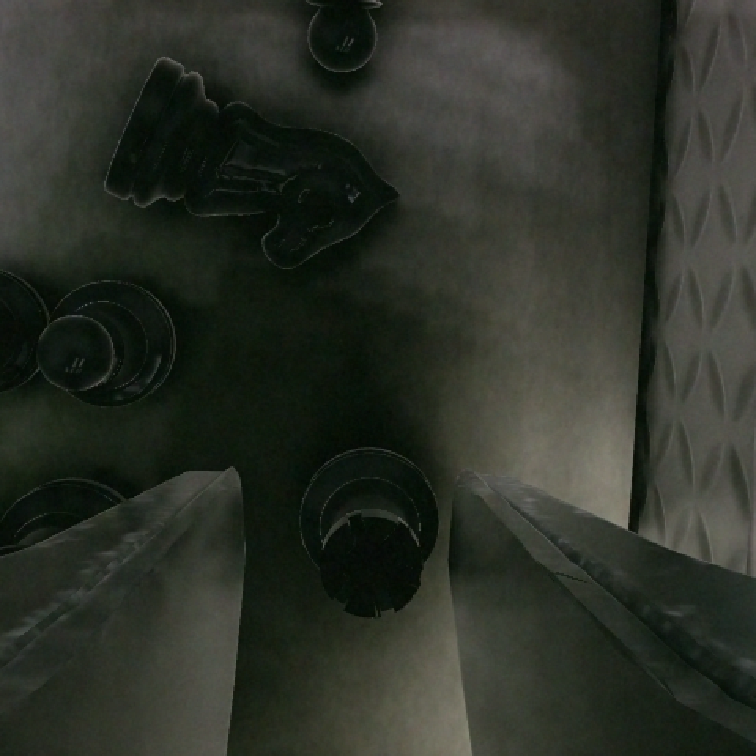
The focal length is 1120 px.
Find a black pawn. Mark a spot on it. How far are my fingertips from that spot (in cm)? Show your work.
Where the fingertips would meet: at (346, 464), depth ≈ 10.0 cm
Black pawn: at (93, 331), depth ≈ 12.1 cm
Forward = object depth - fingertip depth = 12.1 - 10.0 = 2.1 cm
Right of the fingertips ≈ -2.7 cm
Down from the fingertips ≈ -1.3 cm
Distance = √(forward² + right² + down²) = √(2.1² + (-2.7)² + (-1.3)²) = 3.7 cm
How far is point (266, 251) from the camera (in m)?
0.136
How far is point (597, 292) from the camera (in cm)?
14.3
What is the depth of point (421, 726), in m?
0.148
